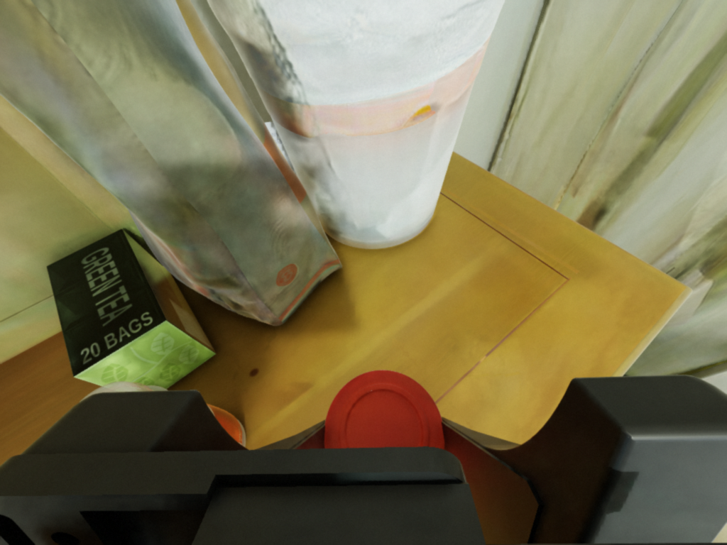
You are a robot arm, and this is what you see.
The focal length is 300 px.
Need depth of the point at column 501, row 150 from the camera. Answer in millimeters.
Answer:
The depth is 912 mm.
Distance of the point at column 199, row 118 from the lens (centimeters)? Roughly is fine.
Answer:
Somewhere near 19 cm.
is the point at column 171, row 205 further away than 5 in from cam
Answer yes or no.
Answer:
yes
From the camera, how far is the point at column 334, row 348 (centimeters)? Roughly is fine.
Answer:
Estimated at 30 cm.
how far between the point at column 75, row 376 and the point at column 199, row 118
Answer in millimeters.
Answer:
That's roughly 201 mm.
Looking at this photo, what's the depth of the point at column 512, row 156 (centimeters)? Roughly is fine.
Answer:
Its depth is about 91 cm.
